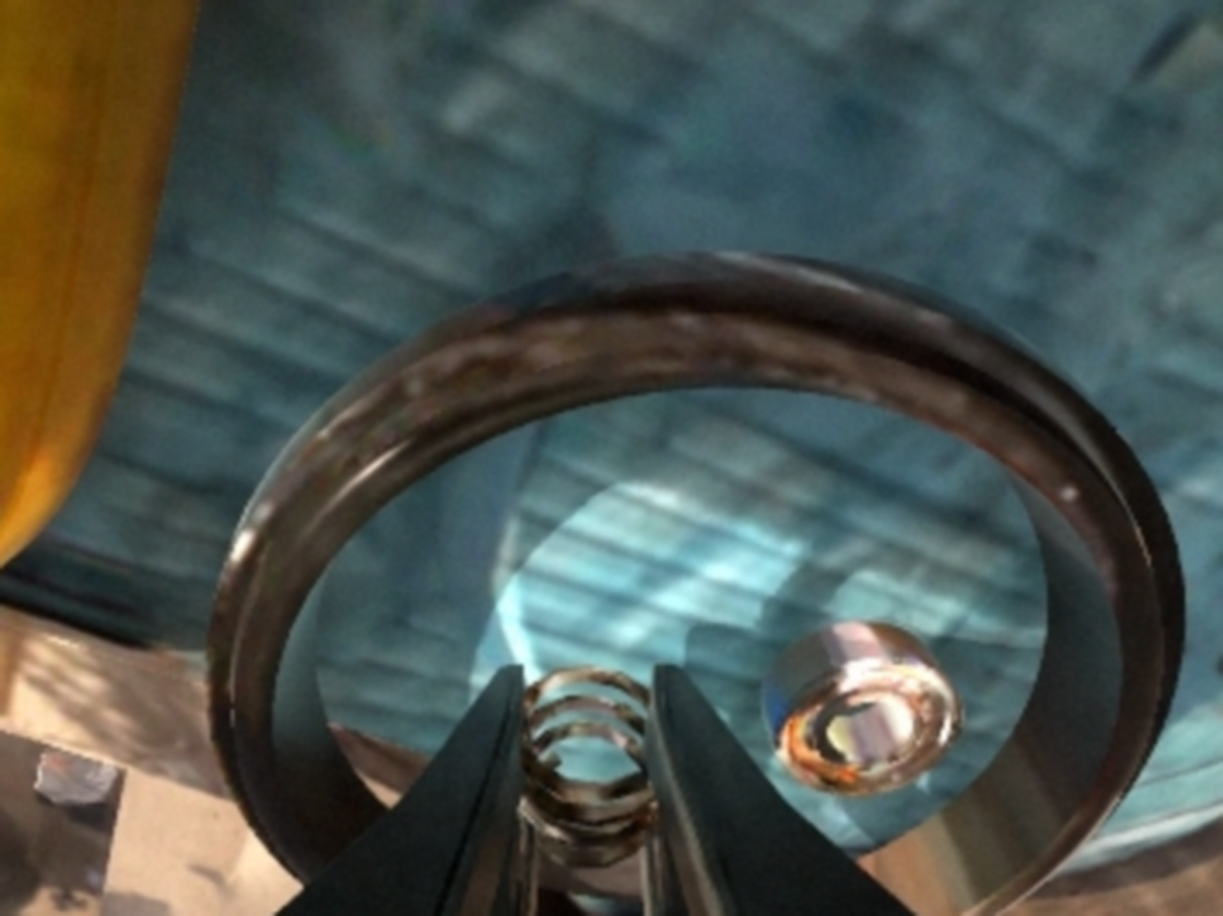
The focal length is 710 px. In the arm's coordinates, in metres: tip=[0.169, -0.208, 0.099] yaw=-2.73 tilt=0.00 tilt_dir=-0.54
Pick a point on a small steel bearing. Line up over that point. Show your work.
Small steel bearing: at (897, 680)
Spot straight below the gripper: (583, 581)
Error right in the image ≈ 0.053 m
Error up in the image ≈ -0.012 m
Image right, in the arm's axes = (cos(yaw), sin(yaw)) = (cos(-2.73), sin(-2.73)) = (-0.916, -0.400)
Image up, in the arm's axes = (-sin(yaw), cos(yaw)) = (0.400, -0.916)
Move = error right × image right + error up × image up = 0.053 × (-0.916, -0.400) + (-0.012) × (0.400, -0.916) = (-0.053, -0.010) m
Goal = tip + move = (0.169, -0.208) + (-0.053, -0.010) = (0.116, -0.218) m
Distance to move = √((-0.053)² + (-0.010)²) = 0.054 m
Lined up before the move (within 0.02 m)? 0.054 ≥ 0.02, so no
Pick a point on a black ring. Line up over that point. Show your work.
Black ring: at (563, 359)
Spot straight below the gripper: (583, 581)
Error right in the image ≈ -0.002 m
Error up in the image ≈ 0.049 m
Image right, in the arm's axes = (cos(yaw), sin(yaw)) = (cos(-2.73), sin(-2.73)) = (-0.916, -0.400)
Image up, in the arm's axes = (-sin(yaw), cos(yaw)) = (0.400, -0.916)
Move = error right × image right + error up × image up = -0.002 × (-0.916, -0.400) + 0.049 × (0.400, -0.916) = (0.021, -0.044) m
Goal = tip + move = (0.169, -0.208) + (0.021, -0.044) = (0.190, -0.252) m
Distance to move = √(0.021² + (-0.044)²) = 0.049 m
Lined up before the move (within 0.02 m)? 0.049 ≥ 0.02, so no
